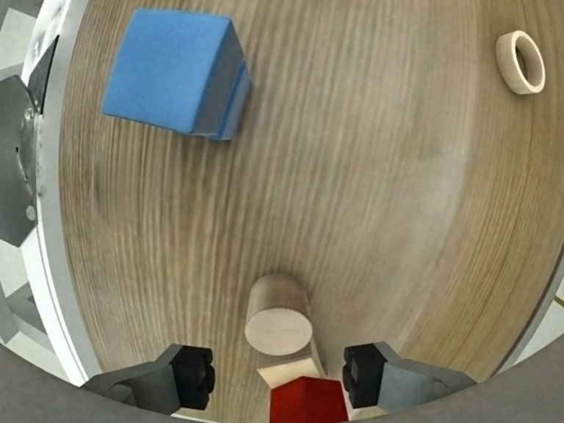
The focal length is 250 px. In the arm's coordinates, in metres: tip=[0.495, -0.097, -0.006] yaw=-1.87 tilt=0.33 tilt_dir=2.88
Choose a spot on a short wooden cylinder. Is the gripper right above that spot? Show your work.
Short wooden cylinder: at (269, 320)
Going straight down, the gripper lands at: (277, 331)
Gap right in the picture ≈ -0.003 m
Gap up in the picture ≈ 0.006 m
Picture right, in the arm's axes = (cos(yaw), sin(yaw)) = (cos(-1.87), sin(-1.87)) = (-0.295, -0.956)
Picture up, in the arm's axes = (-sin(yaw), cos(yaw)) = (0.956, -0.295)
Move = gap right × picture right + gap up × picture up = -0.003 × (-0.295, -0.956) + 0.006 × (0.956, -0.295) = (0.007, 0.001) m
New position = tip + move = (0.495, -0.097) + (0.007, 0.001) = (0.502, -0.096) m
Distance to move = √(0.007² + 0.001²) = 0.007 m
Lined up (within 0.02 m)? 0.007 < 0.02, so yes
